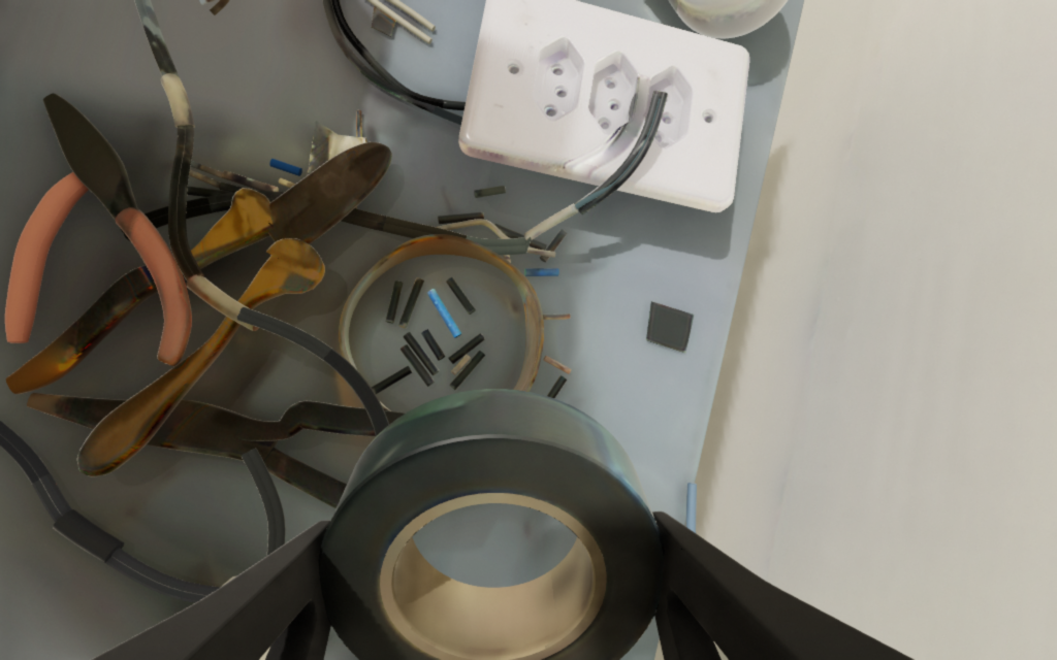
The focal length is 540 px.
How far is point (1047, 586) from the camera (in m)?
0.286
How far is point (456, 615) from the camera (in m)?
0.113
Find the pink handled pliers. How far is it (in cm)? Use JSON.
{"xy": [105, 180], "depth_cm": 21.1}
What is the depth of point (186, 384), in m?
0.196
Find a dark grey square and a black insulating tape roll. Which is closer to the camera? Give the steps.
Dark grey square: at (669, 331), depth ≈ 24.9 cm
Black insulating tape roll: at (505, 439), depth ≈ 8.9 cm
Compare the depths: 8.9 < 24.9
Closer: black insulating tape roll
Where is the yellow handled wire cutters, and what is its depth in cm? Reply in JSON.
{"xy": [309, 212], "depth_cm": 21.5}
